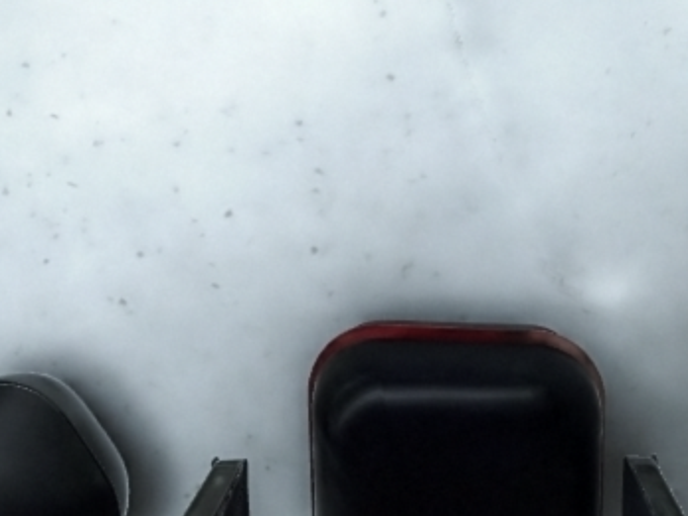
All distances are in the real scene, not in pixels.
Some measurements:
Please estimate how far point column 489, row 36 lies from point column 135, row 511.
0.164 m

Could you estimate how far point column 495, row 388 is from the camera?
0.134 m

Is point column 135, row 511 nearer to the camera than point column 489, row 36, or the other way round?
Point column 489, row 36

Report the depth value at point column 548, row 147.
0.142 m

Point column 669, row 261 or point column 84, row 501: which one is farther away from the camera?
Point column 84, row 501

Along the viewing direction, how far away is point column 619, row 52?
0.130 m

